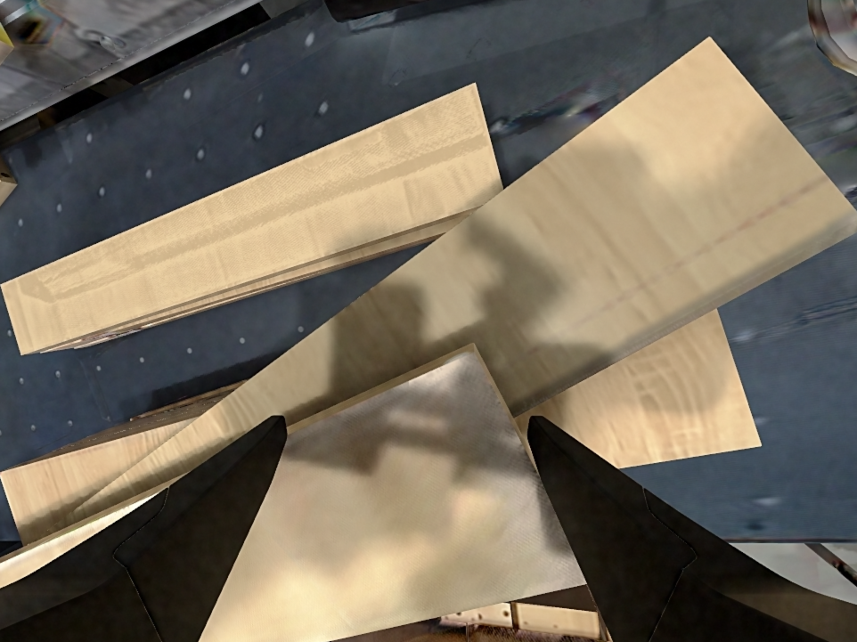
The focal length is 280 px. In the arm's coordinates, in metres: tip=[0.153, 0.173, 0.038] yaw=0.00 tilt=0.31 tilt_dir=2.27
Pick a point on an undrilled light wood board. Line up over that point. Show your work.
Undrilled light wood board: pixel (293, 198)
Going straight down, the gripper lands at: (407, 422)
Offset right in the image ~ -0.129 m
Offset up in the image ~ 0.126 m
Image right, in the arm's axes = (cos(yaw), sin(yaw)) = (cos(0.00), sin(0.00)) = (1.000, 0.000)
Image up, in the arm's axes = (-sin(yaw), cos(yaw)) = (0.000, 1.000)
Move = offset right * image right + offset up * image up = -0.129 * (1.000, 0.000) + 0.126 * (0.000, 1.000) = (-0.129, 0.126) m
Target = tip + move = (0.153, 0.173) + (-0.129, 0.126) = (0.024, 0.299) m
Length of the move = sqrt((-0.129)**2 + 0.126**2) = 0.180 m
Lined up already (within 0.02 m)? 0.180 >= 0.02, so no
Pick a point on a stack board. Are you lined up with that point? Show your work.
Stack board: pixel (392, 246)
Going straight down, the gripper lands at: (407, 422)
Offset right in the image ~ -0.044 m
Offset up in the image ~ 0.084 m
Image right, in the arm's axes = (cos(yaw), sin(yaw)) = (cos(0.00), sin(0.00)) = (1.000, 0.000)
Image up, in the arm's axes = (-sin(yaw), cos(yaw)) = (0.000, 1.000)
Move = offset right * image right + offset up * image up = -0.044 * (1.000, 0.000) + 0.084 * (0.000, 1.000) = (-0.044, 0.084) m
Target = tip + move = (0.153, 0.173) + (-0.044, 0.084) = (0.109, 0.257) m
Length of the move = sqrt((-0.044)**2 + 0.084**2) = 0.095 m
Lined up (within 0.02 m)? 0.095 >= 0.02, so no
